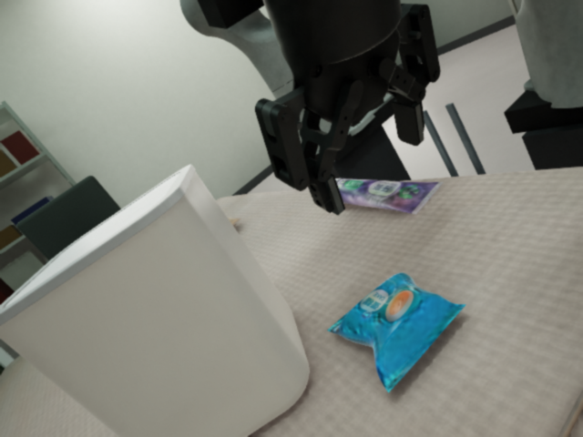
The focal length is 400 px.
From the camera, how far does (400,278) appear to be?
11.18 inches

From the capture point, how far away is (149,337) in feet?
0.77

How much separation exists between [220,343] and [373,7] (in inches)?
8.20

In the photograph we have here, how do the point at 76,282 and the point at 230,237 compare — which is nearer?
the point at 76,282

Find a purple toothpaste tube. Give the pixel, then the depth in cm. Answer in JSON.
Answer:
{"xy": [415, 198], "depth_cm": 41.9}

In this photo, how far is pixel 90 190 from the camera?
6.337 feet

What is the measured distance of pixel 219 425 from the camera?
0.26 meters

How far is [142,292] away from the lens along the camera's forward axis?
0.23 m

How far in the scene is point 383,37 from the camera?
0.22 metres

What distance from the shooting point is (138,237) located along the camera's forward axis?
21.7 centimetres

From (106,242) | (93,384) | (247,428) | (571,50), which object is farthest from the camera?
(571,50)

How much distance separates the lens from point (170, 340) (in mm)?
239

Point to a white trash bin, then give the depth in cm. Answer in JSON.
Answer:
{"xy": [127, 353], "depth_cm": 23.6}

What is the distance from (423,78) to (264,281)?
199 mm

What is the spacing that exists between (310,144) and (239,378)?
163 mm

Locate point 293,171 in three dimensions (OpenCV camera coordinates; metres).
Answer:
(0.001, -0.030, 0.253)

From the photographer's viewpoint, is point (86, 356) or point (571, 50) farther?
point (571, 50)

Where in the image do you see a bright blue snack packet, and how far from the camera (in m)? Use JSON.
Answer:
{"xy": [391, 320], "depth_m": 0.253}

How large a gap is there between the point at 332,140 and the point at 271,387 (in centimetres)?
16.6

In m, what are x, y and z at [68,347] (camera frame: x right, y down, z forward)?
(-0.128, 0.074, 0.229)
